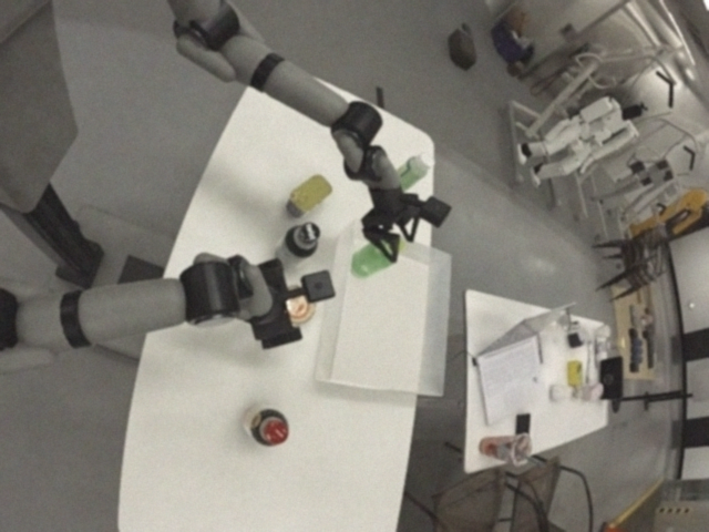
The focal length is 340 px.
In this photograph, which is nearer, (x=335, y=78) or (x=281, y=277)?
(x=281, y=277)

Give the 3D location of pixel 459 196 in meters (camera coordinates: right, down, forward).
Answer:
(0.733, -0.485, 2.254)

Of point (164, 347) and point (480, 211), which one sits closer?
point (164, 347)

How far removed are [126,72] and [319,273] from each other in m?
1.834

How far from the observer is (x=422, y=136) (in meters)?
1.011

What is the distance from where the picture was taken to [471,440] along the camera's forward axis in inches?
35.63

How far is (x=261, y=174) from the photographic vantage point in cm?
70.9

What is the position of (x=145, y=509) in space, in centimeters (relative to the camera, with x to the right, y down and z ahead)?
(-37.2, 43.4, 40.9)

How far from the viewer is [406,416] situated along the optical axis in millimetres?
709

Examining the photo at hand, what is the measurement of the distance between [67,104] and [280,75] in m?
0.321

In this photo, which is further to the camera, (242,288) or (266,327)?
(266,327)

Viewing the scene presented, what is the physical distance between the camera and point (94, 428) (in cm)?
92.9

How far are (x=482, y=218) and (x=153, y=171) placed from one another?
6.908ft

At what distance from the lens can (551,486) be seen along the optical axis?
141.7cm

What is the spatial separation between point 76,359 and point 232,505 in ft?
3.255

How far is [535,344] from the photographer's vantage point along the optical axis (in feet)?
3.784

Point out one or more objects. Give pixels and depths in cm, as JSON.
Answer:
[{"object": "gold lidded rectangular can", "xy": [298, 206], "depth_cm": 67.6}, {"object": "black bottle", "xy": [288, 252], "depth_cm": 60.4}, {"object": "laptop", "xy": [520, 372], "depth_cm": 106.7}, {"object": "chair", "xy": [482, 488], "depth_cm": 117.6}, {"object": "red-capped bottle", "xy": [257, 420], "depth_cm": 47.9}]

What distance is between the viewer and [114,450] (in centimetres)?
94.2
